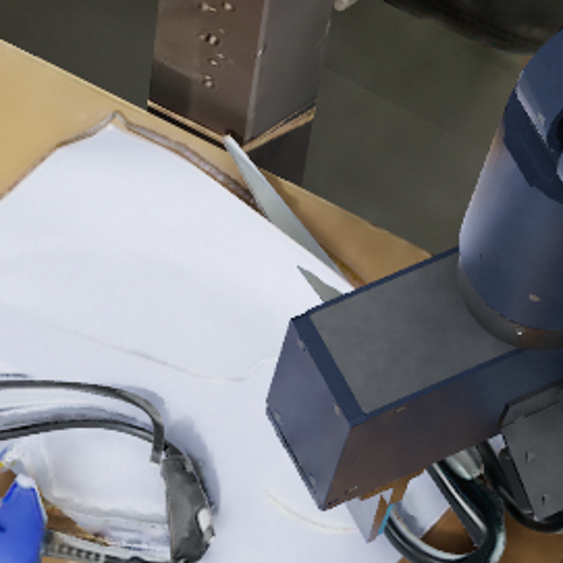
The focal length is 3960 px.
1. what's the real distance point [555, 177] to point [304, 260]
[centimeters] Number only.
32
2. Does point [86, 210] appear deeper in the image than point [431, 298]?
yes
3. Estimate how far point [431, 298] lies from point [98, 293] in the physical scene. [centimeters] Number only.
24
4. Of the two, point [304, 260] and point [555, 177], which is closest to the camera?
point [555, 177]
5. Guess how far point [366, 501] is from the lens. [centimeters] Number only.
141
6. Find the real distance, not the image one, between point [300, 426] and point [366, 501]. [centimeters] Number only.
11
